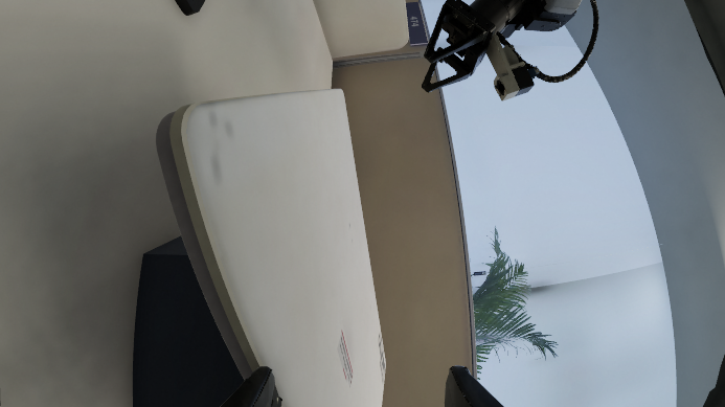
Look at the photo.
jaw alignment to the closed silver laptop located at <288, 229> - 0.029m left / 0.026m up
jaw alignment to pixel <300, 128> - 0.029m left / 0.061m up
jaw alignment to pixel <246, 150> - 0.037m left / 0.063m up
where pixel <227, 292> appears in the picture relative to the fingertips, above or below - above
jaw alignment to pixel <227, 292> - 0.037m left / 0.030m up
